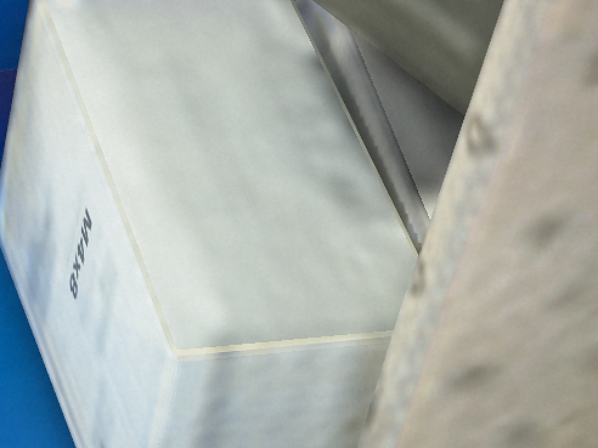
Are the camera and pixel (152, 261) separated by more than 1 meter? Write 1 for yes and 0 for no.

0

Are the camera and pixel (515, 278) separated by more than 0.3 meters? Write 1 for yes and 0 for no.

1

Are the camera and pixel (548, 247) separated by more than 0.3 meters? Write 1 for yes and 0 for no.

1

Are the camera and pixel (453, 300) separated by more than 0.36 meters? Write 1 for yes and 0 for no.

1

